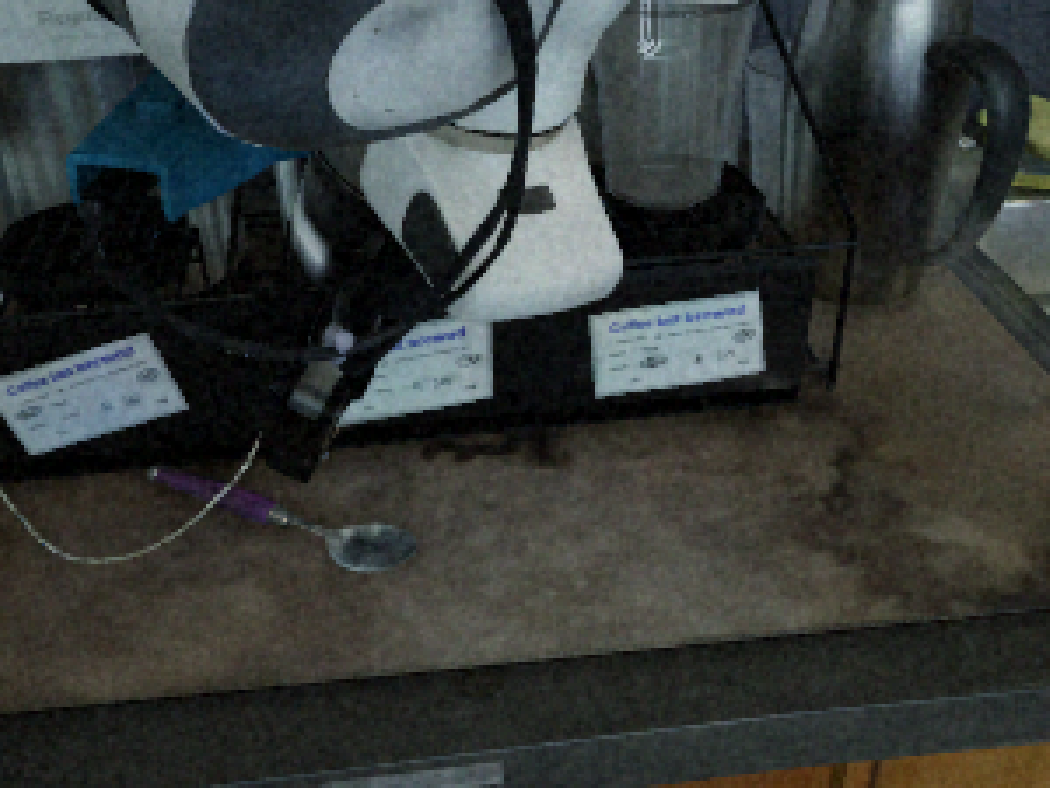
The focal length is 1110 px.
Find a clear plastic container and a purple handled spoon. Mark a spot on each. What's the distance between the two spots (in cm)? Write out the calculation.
Clear plastic container: pixel (680, 124), depth ~ 59.9 cm
Purple handled spoon: pixel (358, 555), depth ~ 56.2 cm
Gap across the image ~ 28.2 cm
Depth gap = 59.9 - 56.2 = 3.7 cm
Distance = sqrt(gap across the image**2 + depth gap**2) = sqrt(28.2**2 + 3.7**2) = 28.4 cm
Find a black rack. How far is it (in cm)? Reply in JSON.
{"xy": [456, 365], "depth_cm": 61.2}
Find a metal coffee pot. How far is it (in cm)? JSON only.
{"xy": [890, 78], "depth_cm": 65.1}
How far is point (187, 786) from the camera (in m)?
0.46
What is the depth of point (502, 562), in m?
0.55
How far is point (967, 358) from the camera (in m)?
0.68
